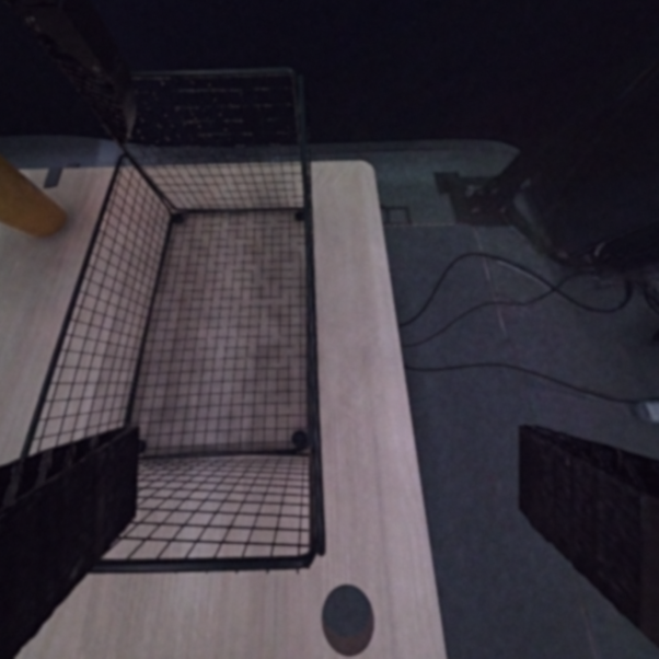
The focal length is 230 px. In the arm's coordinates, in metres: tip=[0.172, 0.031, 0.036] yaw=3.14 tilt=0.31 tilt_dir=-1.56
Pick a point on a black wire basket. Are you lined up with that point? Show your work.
Black wire basket: at (180, 564)
Going straight down, the gripper lands at: (319, 417)
Error right in the image ≈ -0.059 m
Error up in the image ≈ -0.055 m
Image right, in the arm's axes = (cos(yaw), sin(yaw)) = (cos(3.14), sin(3.14)) = (-1.000, 0.002)
Image up, in the arm's axes = (-sin(yaw), cos(yaw)) = (-0.002, -1.000)
Move = error right × image right + error up × image up = -0.059 × (-1.000, 0.002) + (-0.055) × (-0.002, -1.000) = (0.059, 0.055) m
Goal = tip + move = (0.172, 0.031) + (0.059, 0.055) = (0.231, 0.086) m
Length of the move = √(0.059² + 0.055²) = 0.081 m
Lined up (within 0.02 m)? 0.081 ≥ 0.02, so no
